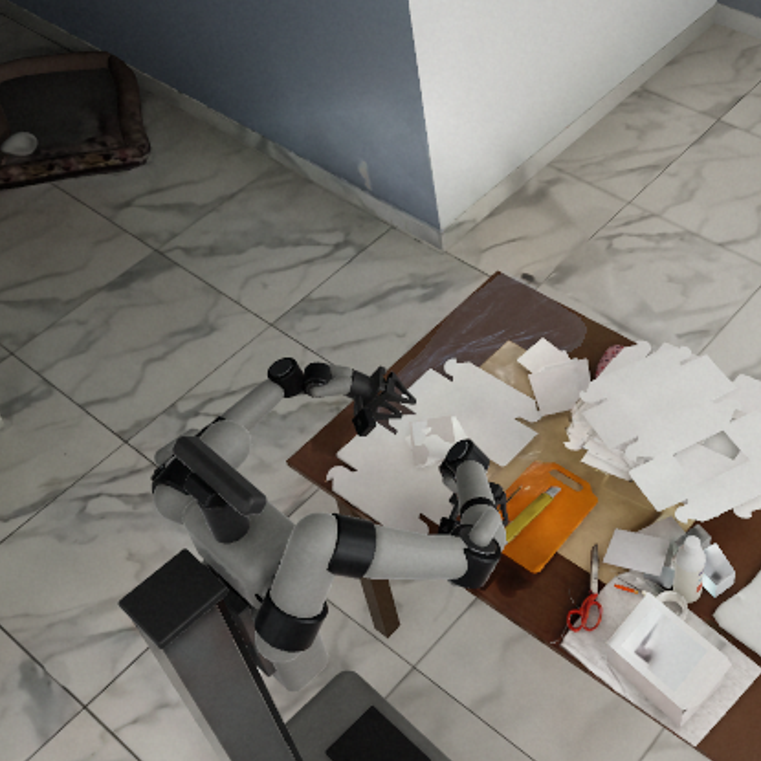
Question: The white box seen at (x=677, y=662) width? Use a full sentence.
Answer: The span of the white box seen at (x=677, y=662) from edge to edge is 0.19 metres.

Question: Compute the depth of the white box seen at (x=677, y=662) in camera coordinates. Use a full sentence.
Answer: In camera coordinates, the white box seen at (x=677, y=662) has a depth of 1.98 metres.

